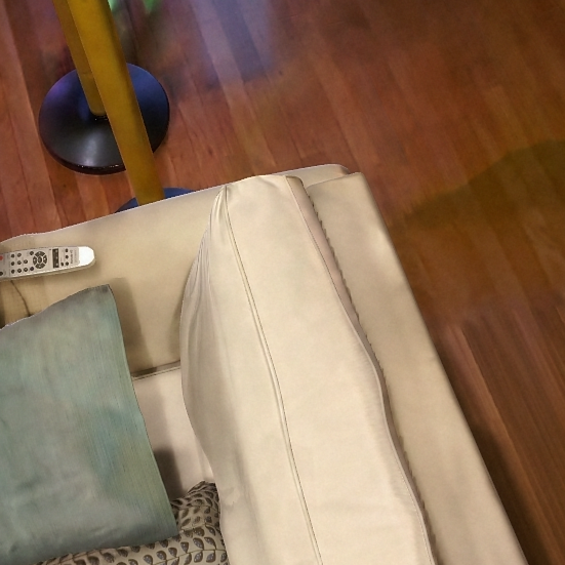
farther one between the grey remote @ x=29, y=258 and the white back cushion @ x=333, y=499: The grey remote.
d_depth(the yellow belt post @ x=103, y=39, the surface at x=281, y=206): 0.25 meters.
more remote of the surface at x=1, y=106 and the surface at x=490, y=344: The surface at x=1, y=106.
camera depth of the surface at x=505, y=284: 2.17 meters.
the surface at x=263, y=448 camera depth: 1.18 meters.
the surface at x=488, y=239 depth from viewpoint: 2.22 meters.
